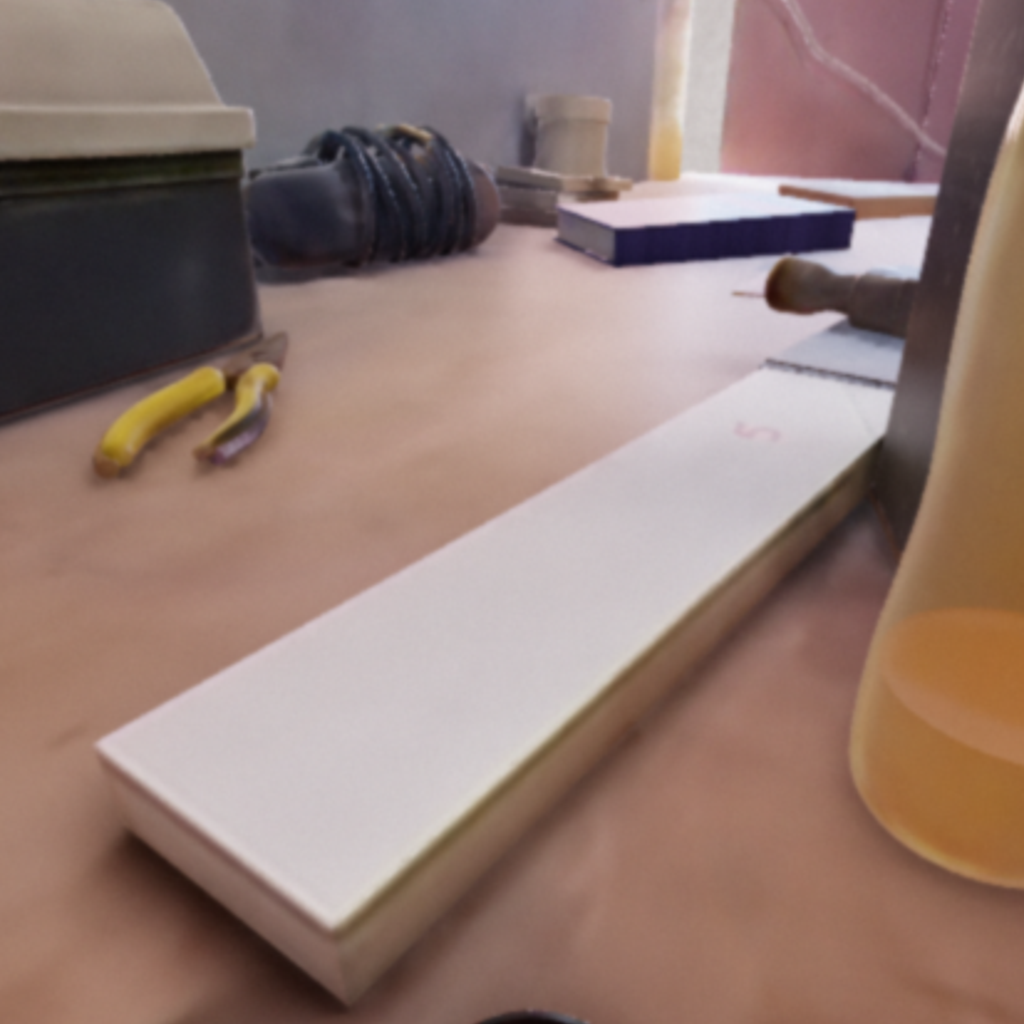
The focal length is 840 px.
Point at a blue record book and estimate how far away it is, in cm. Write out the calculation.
Pixel: (603, 234)
Edges: (553, 238), (855, 218)
Size in the image = sqrt((855 - 553)^2 + (238 - 218)^2) = 303 px
Real size: about 25.1 cm
Distance = focal length * real size / size in the image = 840 * 25.1 / 303 = 69.6 cm
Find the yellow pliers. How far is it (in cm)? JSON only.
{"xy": [199, 390], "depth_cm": 36.0}
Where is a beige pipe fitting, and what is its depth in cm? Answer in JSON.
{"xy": [576, 135], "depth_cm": 86.8}
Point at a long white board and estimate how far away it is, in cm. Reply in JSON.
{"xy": [447, 717], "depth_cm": 15.8}
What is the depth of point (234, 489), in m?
0.299
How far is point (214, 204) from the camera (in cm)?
40.7
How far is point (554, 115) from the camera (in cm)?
86.2
